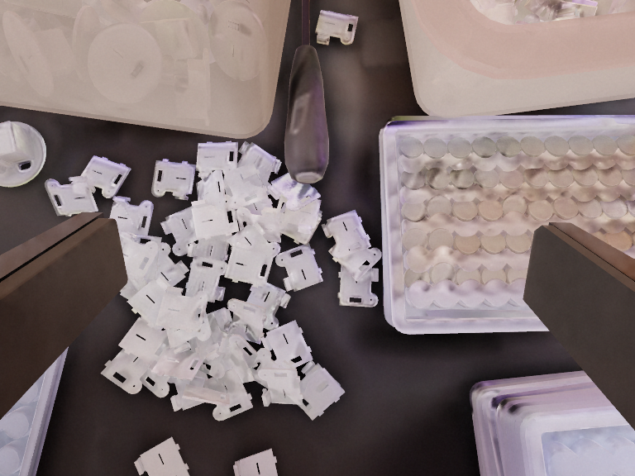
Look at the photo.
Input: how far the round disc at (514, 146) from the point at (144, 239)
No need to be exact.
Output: About 18 cm
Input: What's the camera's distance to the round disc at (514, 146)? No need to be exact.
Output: About 19 cm
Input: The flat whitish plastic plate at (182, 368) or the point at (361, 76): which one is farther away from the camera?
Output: The point at (361, 76)
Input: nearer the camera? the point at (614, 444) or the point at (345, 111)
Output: The point at (614, 444)
